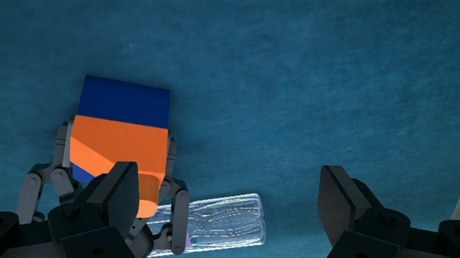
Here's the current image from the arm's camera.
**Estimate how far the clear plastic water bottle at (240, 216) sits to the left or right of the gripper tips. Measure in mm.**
About 12 mm right, I think.

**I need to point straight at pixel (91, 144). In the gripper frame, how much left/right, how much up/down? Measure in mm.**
Move 91 mm left and 18 mm down.

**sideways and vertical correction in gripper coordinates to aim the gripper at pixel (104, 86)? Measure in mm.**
You'd move 92 mm left and 13 mm up.

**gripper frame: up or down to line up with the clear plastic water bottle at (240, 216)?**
The gripper should go down.

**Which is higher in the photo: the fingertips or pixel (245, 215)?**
In the photo, the fingertips appear higher than pixel (245, 215).

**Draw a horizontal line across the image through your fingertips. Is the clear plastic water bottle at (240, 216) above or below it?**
In the image, the clear plastic water bottle at (240, 216) is below the fingertips.

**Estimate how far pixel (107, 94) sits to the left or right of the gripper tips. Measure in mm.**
About 89 mm left, I think.

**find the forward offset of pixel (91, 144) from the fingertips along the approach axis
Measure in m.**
Estimated 0.101 m.

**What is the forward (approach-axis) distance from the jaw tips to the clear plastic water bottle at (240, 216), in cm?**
I'd say 23.9 cm.

